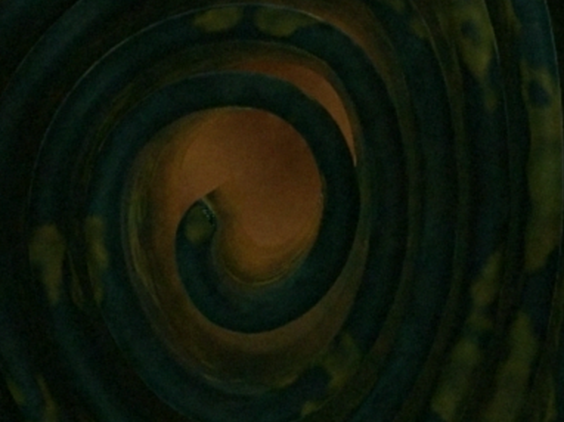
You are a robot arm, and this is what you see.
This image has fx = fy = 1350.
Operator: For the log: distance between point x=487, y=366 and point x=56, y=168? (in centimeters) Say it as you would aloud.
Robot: Four centimetres.
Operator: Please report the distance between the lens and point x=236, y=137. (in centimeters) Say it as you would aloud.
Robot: Twenty-three centimetres.
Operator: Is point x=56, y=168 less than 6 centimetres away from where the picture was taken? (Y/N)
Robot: N.
